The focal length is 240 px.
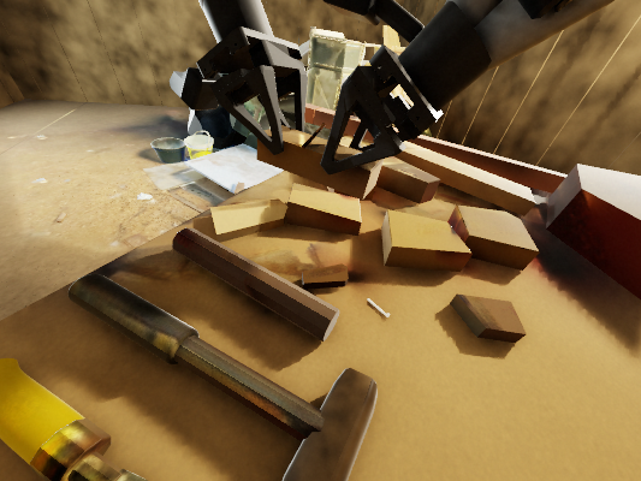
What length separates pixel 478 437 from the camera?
0.653 feet

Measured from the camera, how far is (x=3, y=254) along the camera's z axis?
1272 millimetres

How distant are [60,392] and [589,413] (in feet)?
1.523

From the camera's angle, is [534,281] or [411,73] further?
[534,281]

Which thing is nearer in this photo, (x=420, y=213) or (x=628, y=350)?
(x=628, y=350)

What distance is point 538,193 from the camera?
58.7cm

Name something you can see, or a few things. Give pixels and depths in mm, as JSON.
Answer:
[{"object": "offcut", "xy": [490, 310], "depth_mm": 274}, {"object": "hammer", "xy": [149, 325], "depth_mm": 218}, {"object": "chisel", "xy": [34, 432], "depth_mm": 161}, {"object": "wooden block", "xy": [492, 233], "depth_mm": 360}]

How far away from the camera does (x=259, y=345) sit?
244 mm

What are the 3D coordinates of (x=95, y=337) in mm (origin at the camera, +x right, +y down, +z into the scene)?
(-209, 91, 238)

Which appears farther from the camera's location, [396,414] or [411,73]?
[396,414]

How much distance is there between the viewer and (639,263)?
0.337 metres

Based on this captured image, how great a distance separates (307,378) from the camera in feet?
0.736

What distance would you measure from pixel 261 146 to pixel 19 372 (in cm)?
27.2

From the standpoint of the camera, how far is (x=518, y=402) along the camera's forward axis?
221 mm

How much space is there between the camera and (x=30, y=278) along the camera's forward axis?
118.2 centimetres

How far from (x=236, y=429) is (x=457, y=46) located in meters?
0.325

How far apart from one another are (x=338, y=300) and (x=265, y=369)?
0.109 meters

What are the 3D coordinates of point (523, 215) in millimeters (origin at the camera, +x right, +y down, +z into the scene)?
(428, -51, 489)
